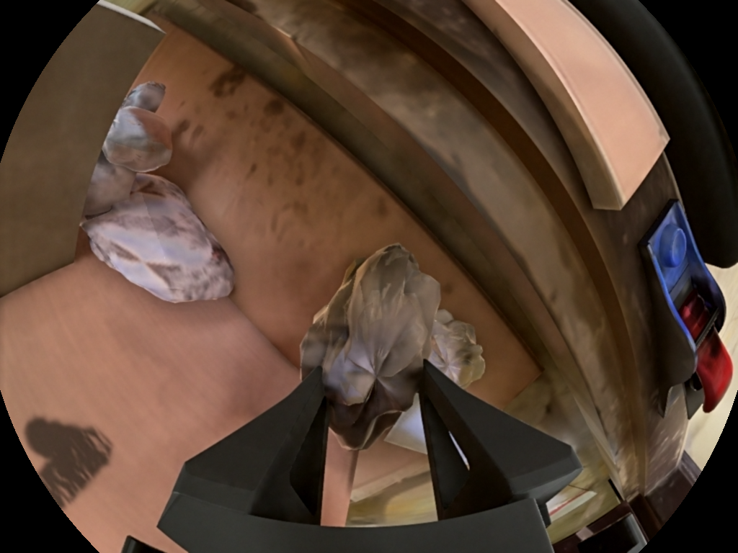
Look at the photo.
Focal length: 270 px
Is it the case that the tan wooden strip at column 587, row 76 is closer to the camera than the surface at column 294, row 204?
yes

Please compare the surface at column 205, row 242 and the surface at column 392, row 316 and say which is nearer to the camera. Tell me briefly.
the surface at column 392, row 316

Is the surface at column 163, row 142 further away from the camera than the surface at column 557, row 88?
yes

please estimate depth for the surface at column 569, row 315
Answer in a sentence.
The camera is 110 mm from the surface at column 569, row 315.

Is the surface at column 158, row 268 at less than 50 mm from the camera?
no

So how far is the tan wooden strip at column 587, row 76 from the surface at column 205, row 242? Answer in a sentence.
It comes to 224 mm.

